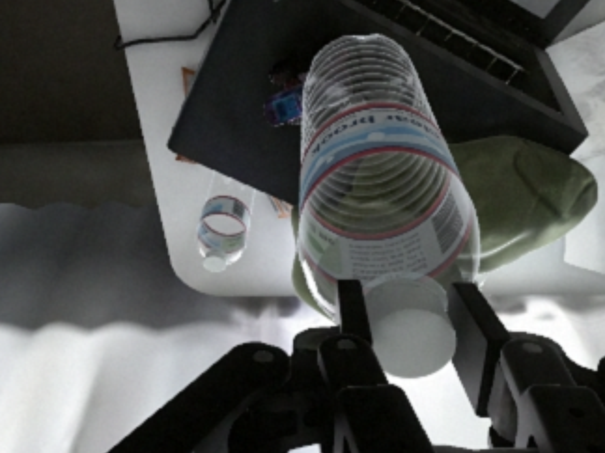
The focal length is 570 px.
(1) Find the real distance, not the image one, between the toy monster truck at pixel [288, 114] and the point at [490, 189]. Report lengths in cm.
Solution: About 19.6 centimeters, straight-line.
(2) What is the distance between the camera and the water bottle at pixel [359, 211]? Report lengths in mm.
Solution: That's 176 millimeters.
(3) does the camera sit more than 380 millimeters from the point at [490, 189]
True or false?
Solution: true
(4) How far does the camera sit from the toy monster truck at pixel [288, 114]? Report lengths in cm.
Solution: Approximately 50.1 centimeters.
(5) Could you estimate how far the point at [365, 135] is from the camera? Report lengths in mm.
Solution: I'd say 205 millimeters.
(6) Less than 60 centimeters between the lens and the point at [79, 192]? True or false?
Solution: false
